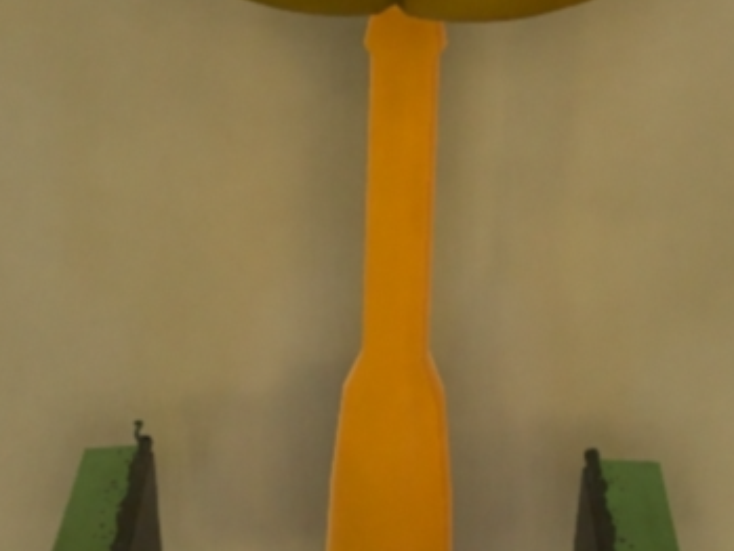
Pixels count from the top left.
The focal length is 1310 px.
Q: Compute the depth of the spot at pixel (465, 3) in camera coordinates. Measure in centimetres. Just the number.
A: 9.6
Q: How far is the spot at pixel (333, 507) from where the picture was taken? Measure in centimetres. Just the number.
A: 14.9
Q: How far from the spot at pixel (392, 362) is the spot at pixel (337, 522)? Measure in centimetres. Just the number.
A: 2.4
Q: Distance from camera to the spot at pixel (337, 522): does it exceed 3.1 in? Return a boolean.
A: True
